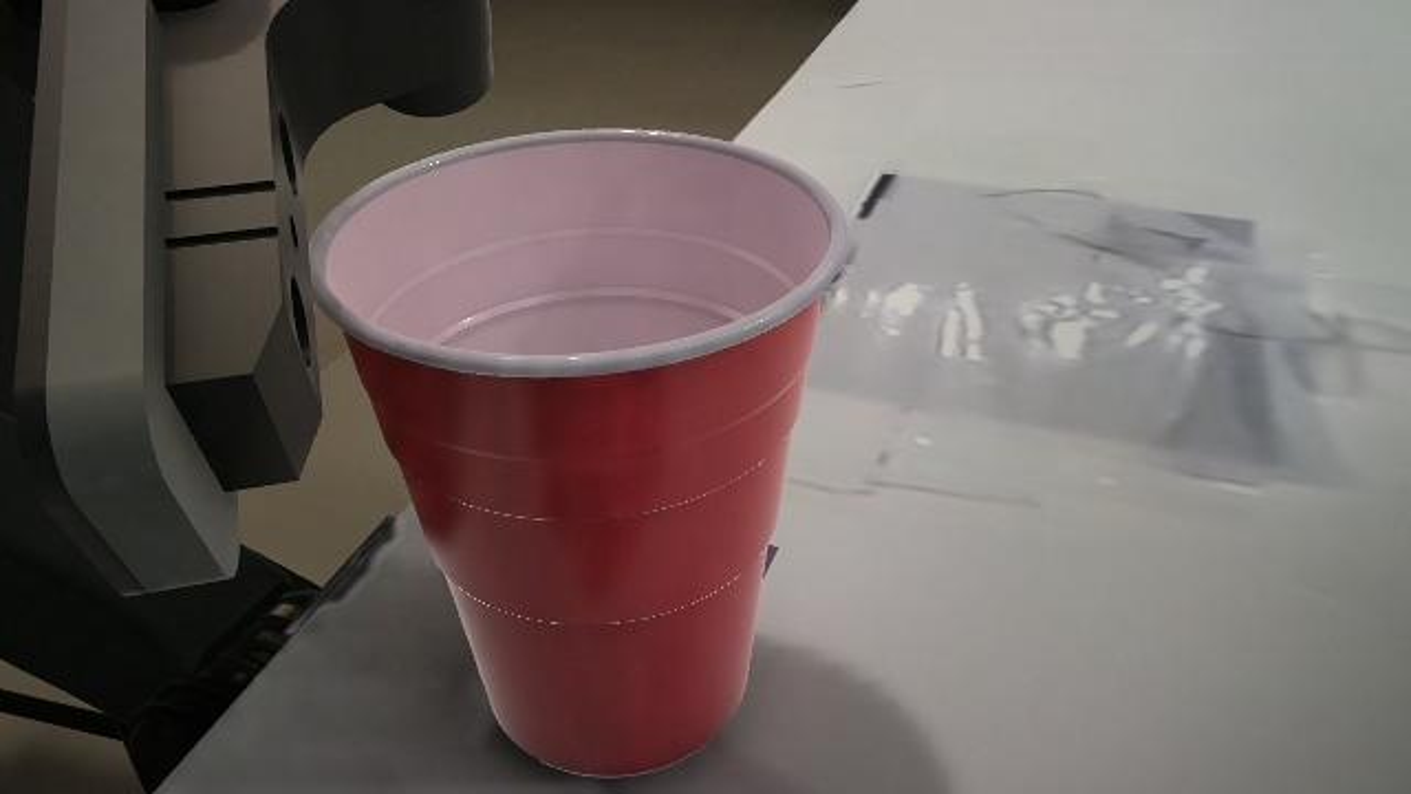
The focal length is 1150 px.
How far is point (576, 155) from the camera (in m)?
0.237
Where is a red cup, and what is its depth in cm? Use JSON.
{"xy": [587, 376], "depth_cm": 16.5}
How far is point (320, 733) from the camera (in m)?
0.250
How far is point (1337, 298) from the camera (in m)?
0.402
